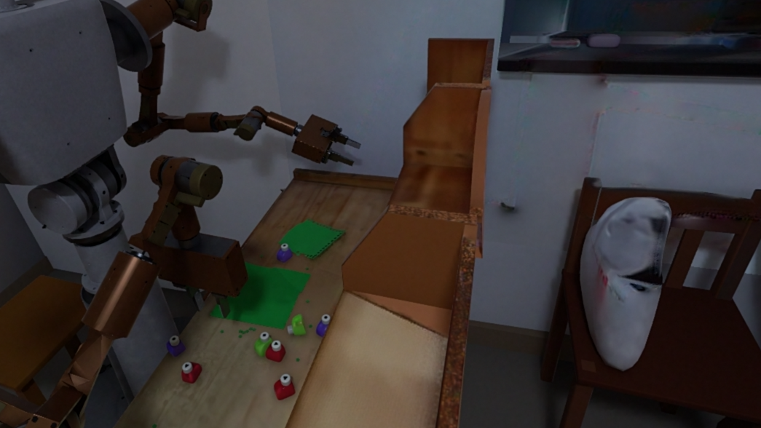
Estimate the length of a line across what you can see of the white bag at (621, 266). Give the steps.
Physical size ≈ 37.8 cm
Opposite edges: (609, 366), (631, 198)
Apparent size = √((631 - 609)² + (366 - 198)²) = 169 px
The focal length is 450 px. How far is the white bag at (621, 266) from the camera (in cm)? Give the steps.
Distance = focal length × physical size / apparent size = 450 × 37.8 / 169 = 100.7 cm
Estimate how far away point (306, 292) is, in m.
0.916
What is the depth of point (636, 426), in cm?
137.1
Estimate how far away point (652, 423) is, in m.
1.374
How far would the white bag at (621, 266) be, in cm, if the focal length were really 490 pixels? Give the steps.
Distance = focal length × physical size / apparent size = 490 × 37.8 / 169 = 109.6 cm
